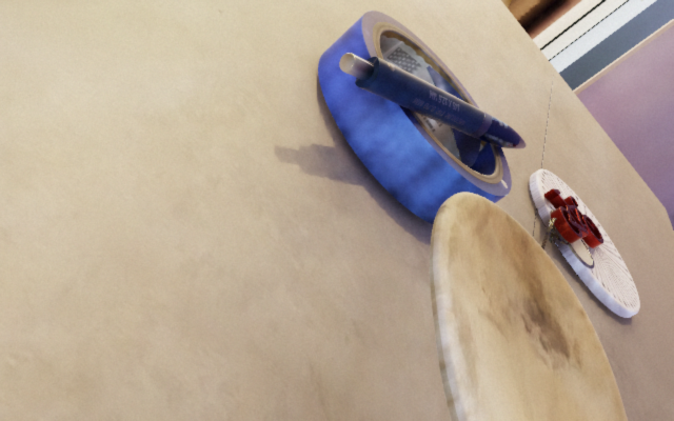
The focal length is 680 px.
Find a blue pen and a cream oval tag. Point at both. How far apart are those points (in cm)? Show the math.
Blue pen: pixel (439, 106), depth ≈ 24.6 cm
Cream oval tag: pixel (582, 252), depth ≈ 37.9 cm
Difference in the image plane ≈ 11.8 cm
Depth difference = 37.9 − 24.6 = 13.3 cm
Distance = √(difference in the image plane² + depth difference²) = √(11.8² + 13.3²) = 17.8 cm
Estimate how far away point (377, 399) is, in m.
0.177
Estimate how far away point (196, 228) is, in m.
0.162
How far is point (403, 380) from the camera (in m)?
0.191
